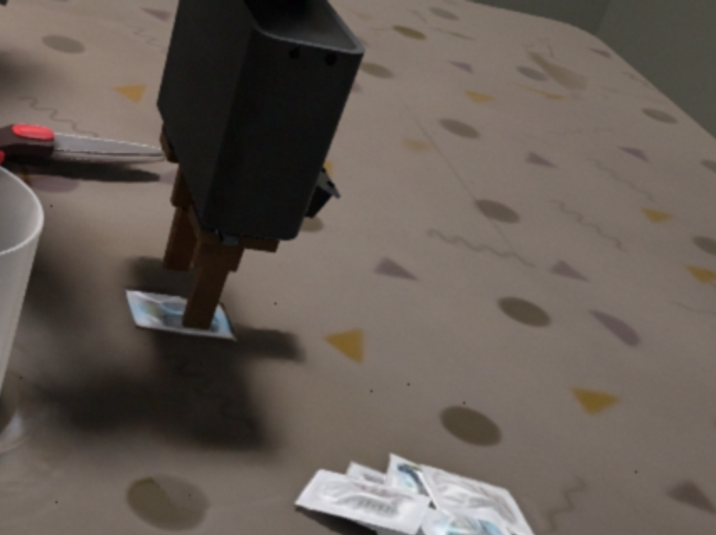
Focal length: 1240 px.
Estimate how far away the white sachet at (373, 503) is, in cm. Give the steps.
True span ≈ 5.3 cm
Endpoints: (305, 486), (422, 516)
Span in pixels = √((422 - 305)² + (516 - 486)²) = 121 px
Distance from the camera = focal length · true span / span in pixels = 1240 · 5.3 / 121 = 54.3 cm
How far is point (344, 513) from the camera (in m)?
0.526
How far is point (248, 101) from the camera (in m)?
0.499
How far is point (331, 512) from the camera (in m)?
0.527
